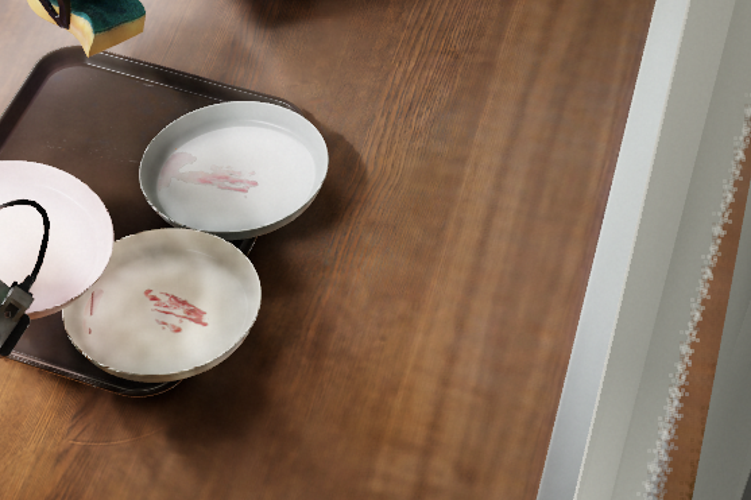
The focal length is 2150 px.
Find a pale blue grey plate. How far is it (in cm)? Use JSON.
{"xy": [229, 185], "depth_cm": 209.6}
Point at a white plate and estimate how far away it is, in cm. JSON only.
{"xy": [165, 282], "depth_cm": 201.9}
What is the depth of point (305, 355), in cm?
197.2
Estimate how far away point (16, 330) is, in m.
1.798
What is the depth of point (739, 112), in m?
0.448
